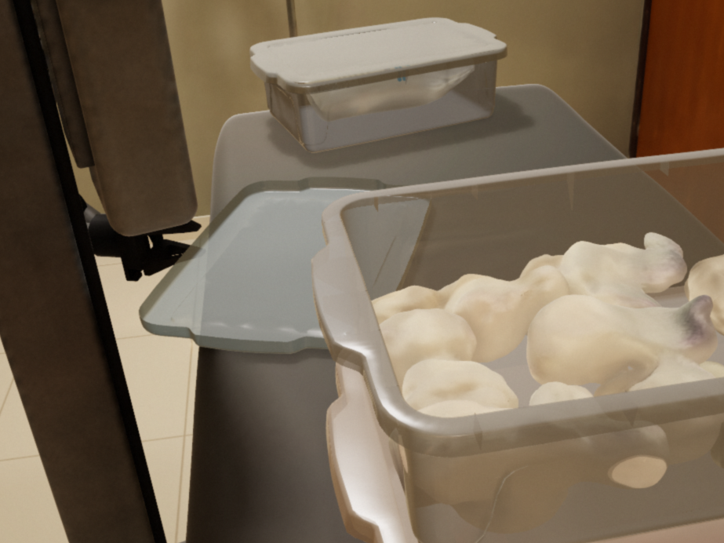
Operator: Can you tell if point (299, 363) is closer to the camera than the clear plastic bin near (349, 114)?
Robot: Yes.
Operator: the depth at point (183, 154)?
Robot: I'd say 0.858m.
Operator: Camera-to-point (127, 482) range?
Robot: It's about 1.039m away.
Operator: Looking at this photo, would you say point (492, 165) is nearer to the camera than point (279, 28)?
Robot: Yes.
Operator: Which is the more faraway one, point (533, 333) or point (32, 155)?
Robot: My answer is point (32, 155).
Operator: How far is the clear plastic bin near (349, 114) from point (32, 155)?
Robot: About 0.611m.
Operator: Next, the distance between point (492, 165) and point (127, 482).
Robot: That's roughly 0.684m.
